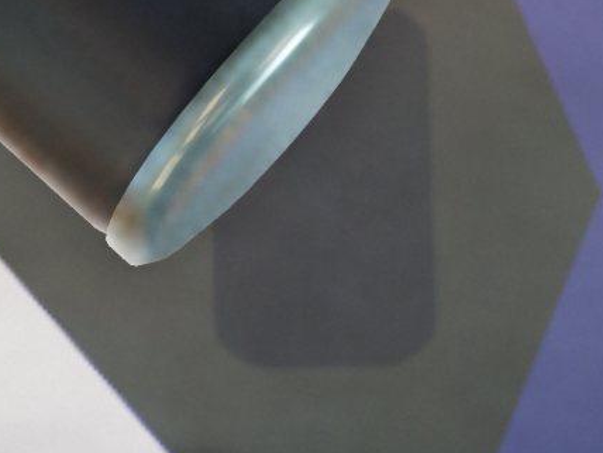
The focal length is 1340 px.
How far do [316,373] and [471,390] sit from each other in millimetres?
15

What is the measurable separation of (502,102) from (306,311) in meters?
0.028

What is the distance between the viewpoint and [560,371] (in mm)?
127

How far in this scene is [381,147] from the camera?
130 mm

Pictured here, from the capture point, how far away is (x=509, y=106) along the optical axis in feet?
0.427

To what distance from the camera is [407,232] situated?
129mm

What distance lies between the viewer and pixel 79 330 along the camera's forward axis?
0.127 meters

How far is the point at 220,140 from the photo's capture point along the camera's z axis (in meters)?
0.064

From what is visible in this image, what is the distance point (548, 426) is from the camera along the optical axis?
126 mm

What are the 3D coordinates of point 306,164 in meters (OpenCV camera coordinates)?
(0.000, -0.006, 0.129)

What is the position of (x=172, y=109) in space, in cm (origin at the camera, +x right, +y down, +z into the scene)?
(-0.6, -0.6, 6.4)

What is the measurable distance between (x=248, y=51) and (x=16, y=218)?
0.071 metres

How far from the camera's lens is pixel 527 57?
131 mm

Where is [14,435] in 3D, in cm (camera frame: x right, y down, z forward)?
(-2.7, 2.0, 12.6)

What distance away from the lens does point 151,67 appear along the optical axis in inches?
2.50
